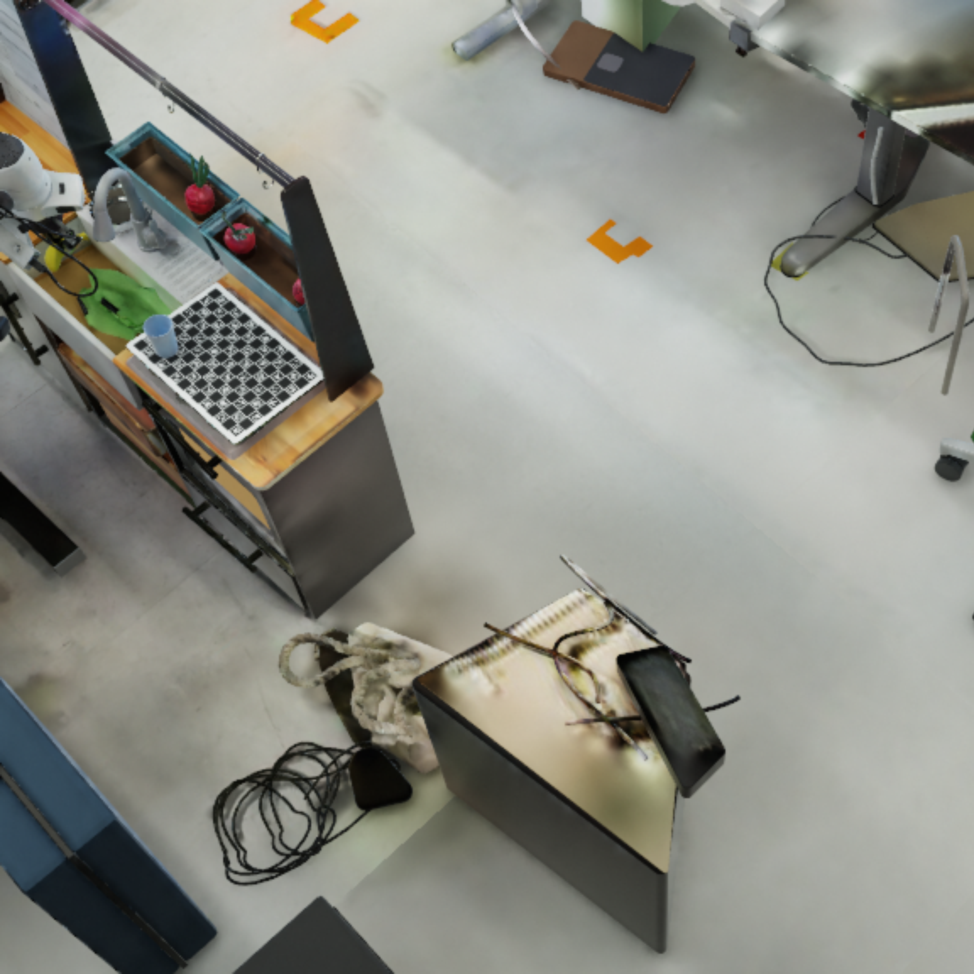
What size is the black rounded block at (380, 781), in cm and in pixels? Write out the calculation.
Physical size ≈ 11.5 cm
Edges: (372, 747), (386, 806)
Size in pixels = √((386 - 372)² + (806 - 747)²) = 61 px
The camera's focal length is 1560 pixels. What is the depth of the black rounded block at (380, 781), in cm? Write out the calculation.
Depth = focal length × physical size / size in pixels = 1560 × 11.5 / 61 = 294.1 cm
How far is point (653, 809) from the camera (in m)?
2.39
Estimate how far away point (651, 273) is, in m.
3.55
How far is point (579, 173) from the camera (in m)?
3.71
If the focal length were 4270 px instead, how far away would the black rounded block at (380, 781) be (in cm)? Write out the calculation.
Depth = focal length × physical size / size in pixels = 4270 × 11.5 / 61 = 805.0 cm
